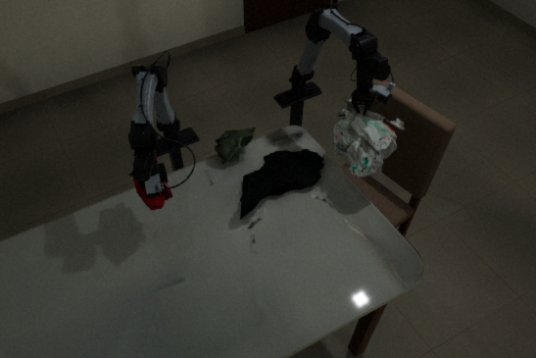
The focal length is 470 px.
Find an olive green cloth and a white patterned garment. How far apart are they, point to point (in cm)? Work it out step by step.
Olive green cloth: pixel (224, 152), depth ≈ 191.8 cm
White patterned garment: pixel (373, 142), depth ≈ 167.7 cm
Offset in the image plane ≈ 54.7 cm
Depth offset = 191.8 - 167.7 = 24.1 cm
Straight-line distance = sqrt(offset in the image plane^2 + depth offset^2) = sqrt(54.7^2 + 24.1^2) = 59.8 cm
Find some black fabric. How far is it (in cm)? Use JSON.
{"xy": [275, 169], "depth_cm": 191.1}
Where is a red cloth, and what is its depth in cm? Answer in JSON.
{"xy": [154, 201], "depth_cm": 157.8}
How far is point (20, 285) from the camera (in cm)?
165.4
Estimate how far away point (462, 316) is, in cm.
241.0
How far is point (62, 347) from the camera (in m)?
1.518
